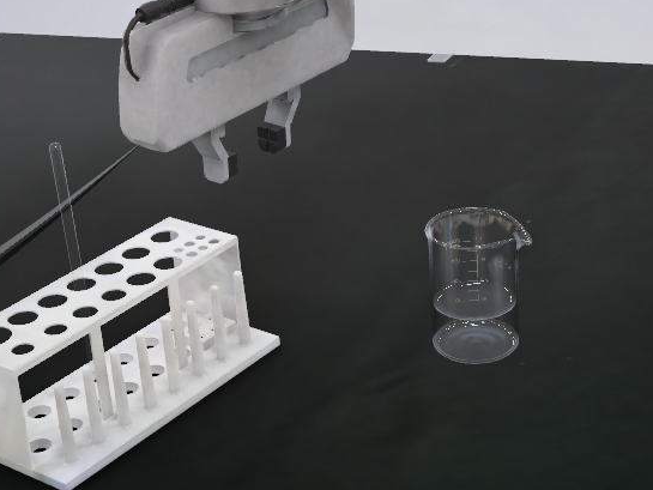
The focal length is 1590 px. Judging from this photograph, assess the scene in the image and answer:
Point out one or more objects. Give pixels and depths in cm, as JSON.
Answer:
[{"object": "clear cylinder", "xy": [60, 168], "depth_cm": 108.7}, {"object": "white test tube rack", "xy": [207, 334], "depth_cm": 120.8}, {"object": "clear glass beaker", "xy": [460, 266], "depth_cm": 113.6}]

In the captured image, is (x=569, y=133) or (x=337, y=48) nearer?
(x=337, y=48)

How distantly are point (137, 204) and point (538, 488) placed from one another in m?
0.578

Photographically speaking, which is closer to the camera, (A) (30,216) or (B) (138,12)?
(B) (138,12)

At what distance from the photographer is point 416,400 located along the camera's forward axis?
1.135m

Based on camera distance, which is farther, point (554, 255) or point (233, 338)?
point (554, 255)

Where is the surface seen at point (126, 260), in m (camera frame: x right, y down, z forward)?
(-0.148, 0.012, 1.174)

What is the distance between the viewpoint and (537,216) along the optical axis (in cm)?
139.0

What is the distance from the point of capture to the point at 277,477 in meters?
1.061

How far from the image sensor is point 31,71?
182.8cm

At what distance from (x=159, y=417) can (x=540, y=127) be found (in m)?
0.604

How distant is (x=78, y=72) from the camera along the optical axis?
1813mm

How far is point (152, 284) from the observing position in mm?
1136

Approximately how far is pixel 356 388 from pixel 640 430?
8.13 inches

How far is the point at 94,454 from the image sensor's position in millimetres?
1085

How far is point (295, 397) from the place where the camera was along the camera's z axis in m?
1.150

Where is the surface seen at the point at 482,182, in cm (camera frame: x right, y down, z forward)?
(14.3, -5.7, 146.2)

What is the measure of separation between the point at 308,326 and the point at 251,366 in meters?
0.070
